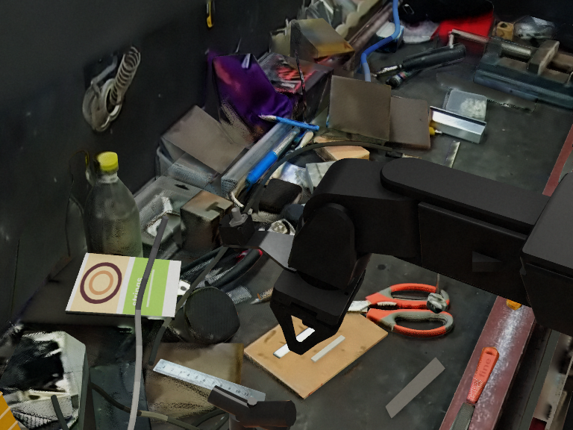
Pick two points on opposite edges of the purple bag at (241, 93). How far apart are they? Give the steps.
Real size ≈ 13.2 cm
Endpoints: (215, 56), (268, 130)
Size in the image = sqrt((268 - 215)^2 + (130 - 56)^2) = 91 px
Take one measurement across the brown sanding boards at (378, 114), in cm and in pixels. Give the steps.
Real size ≈ 16.5 cm
Endpoints: (328, 105), (428, 124)
Size in the image = sqrt((428 - 328)^2 + (124 - 105)^2) = 102 px
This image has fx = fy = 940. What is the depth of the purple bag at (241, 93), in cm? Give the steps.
Distance = focal length * real size / size in the image = 940 * 13.2 / 91 = 136.4 cm
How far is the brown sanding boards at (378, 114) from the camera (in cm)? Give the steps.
Distance = focal length * real size / size in the image = 940 * 16.5 / 102 = 152.1 cm
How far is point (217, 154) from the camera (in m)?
1.351
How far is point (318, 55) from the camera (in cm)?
150.8
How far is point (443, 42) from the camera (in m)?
1.655
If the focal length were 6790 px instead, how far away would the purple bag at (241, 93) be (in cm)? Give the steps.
Distance = focal length * real size / size in the image = 6790 * 13.2 / 91 = 984.9 cm
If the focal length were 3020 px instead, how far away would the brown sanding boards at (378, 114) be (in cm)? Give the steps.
Distance = focal length * real size / size in the image = 3020 * 16.5 / 102 = 488.5 cm
